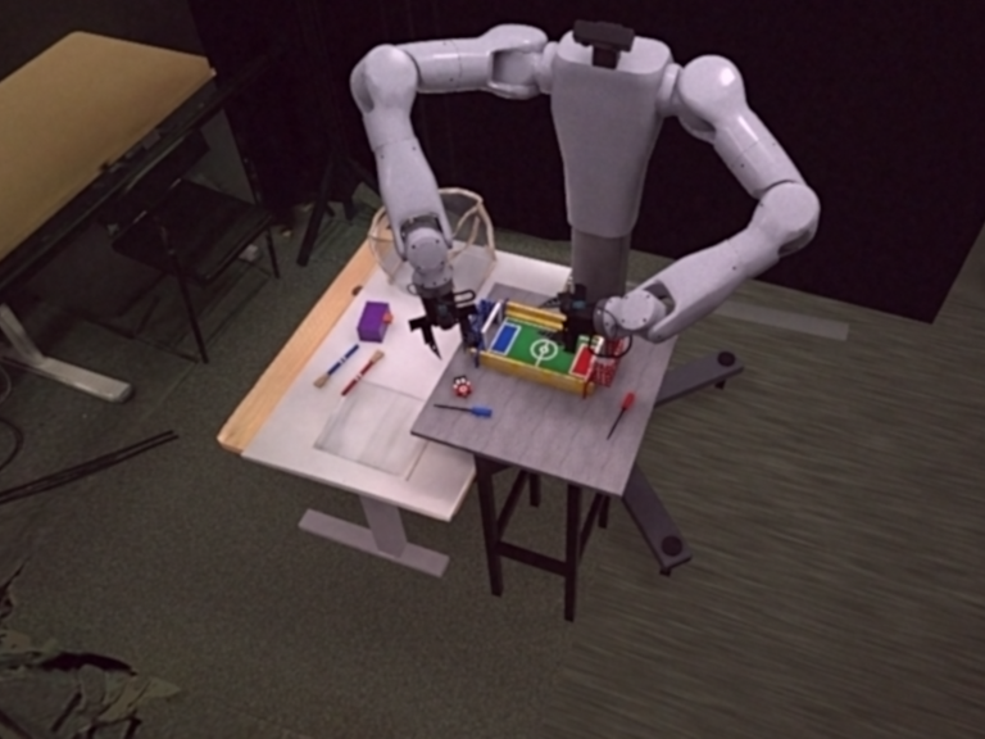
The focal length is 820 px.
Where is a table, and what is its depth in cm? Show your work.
Location: (582, 452)
Opposite edges: (423, 407), (628, 479)
Apparent span = sqrt((628 - 423)^2 + (479 - 407)^2) = 217 px
True span: about 45.1 cm
Depth = focal length * true span / apparent span = 820 * 45.1 / 217 = 170.4 cm
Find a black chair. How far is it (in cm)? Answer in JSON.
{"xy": [187, 230], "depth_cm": 255.9}
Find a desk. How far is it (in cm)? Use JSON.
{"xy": [40, 109], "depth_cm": 257.0}
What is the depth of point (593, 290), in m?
2.011
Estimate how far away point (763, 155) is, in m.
1.481
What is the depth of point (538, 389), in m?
1.749
